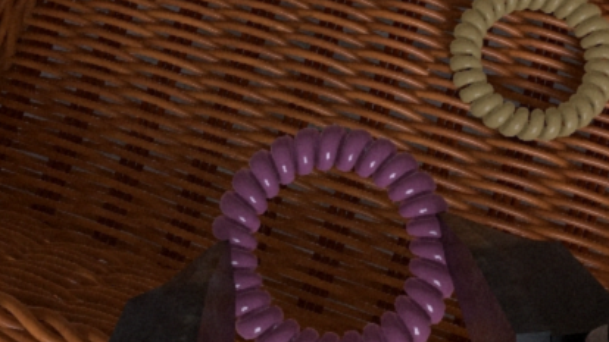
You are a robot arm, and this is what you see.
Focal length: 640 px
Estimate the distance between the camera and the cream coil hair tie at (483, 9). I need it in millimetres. 210 mm
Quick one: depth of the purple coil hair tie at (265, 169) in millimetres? 137 mm
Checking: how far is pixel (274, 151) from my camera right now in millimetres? 138 mm
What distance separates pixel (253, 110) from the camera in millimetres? 214 mm
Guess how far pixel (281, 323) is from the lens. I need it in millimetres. 133 mm
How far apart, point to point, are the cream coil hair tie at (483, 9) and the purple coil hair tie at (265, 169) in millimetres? 111 mm
